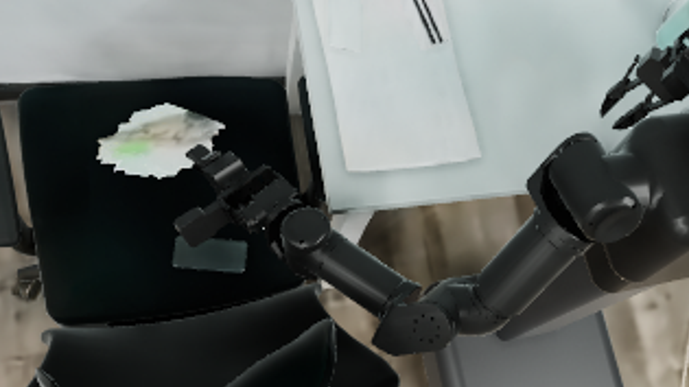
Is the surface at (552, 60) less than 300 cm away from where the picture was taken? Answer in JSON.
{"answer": true}

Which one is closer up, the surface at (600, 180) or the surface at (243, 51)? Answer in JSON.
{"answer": "surface at (600, 180)"}

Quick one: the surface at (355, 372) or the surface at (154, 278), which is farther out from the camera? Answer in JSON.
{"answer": "surface at (154, 278)"}

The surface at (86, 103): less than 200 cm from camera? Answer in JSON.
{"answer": true}

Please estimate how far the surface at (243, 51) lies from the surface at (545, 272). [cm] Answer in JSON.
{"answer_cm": 121}

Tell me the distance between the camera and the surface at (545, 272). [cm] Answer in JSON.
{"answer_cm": 98}

